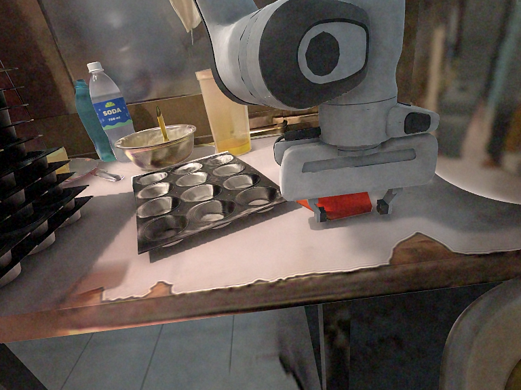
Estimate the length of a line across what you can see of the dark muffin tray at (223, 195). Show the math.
Actual span ~ 25.1 cm
Edge pixels: (136, 215), (268, 178)
Span in the image = sqrt((268 - 136)**2 + (215 - 178)**2) = 137 px
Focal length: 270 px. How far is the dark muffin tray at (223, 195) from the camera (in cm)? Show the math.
Depth = focal length * actual span / span in the image = 270 * 25.1 / 137 = 49.5 cm
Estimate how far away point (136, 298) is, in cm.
32.2
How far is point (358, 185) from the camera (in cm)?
34.9
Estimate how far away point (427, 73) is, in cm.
34.4
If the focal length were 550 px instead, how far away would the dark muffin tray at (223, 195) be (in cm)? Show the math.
Depth = focal length * actual span / span in the image = 550 * 25.1 / 137 = 100.8 cm
